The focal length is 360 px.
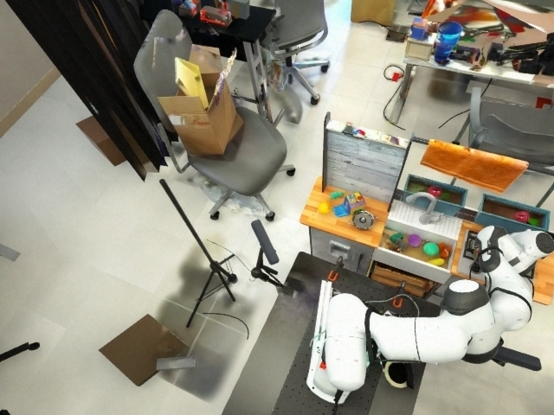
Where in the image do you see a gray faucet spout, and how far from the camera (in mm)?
(413, 196), 1606 mm

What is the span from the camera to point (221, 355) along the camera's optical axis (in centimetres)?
208.6

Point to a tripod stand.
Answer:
(233, 277)

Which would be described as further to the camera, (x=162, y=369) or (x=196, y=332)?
(x=196, y=332)

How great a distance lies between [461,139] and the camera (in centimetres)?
263.8

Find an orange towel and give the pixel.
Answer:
[450,163]

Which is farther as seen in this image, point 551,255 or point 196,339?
point 196,339

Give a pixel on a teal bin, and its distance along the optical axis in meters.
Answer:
(485, 221), 1.606 meters

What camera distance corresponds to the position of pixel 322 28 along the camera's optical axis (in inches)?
102.23

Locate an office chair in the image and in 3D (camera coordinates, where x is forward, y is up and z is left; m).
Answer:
(299,15), at (2.404, 1.266, -0.146)

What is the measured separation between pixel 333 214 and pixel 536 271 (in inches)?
35.44

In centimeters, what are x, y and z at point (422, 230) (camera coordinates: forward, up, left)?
(172.2, -10.8, -69.0)

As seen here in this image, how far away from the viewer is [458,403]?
184.3 cm

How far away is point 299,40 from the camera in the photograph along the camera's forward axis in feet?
8.550

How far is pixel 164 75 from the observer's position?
205.5cm

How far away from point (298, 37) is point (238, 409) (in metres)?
2.328

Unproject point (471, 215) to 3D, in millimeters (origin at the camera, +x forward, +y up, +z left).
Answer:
(1668, -38, -890)

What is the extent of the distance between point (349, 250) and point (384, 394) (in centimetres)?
71.8

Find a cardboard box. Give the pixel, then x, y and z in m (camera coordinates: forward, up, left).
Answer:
(203,118), at (1.923, 0.473, 0.386)

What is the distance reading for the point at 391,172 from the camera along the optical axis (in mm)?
1596

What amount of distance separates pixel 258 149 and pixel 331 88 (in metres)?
1.209

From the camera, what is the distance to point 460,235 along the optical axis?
1.682 metres

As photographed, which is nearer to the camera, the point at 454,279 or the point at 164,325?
the point at 454,279
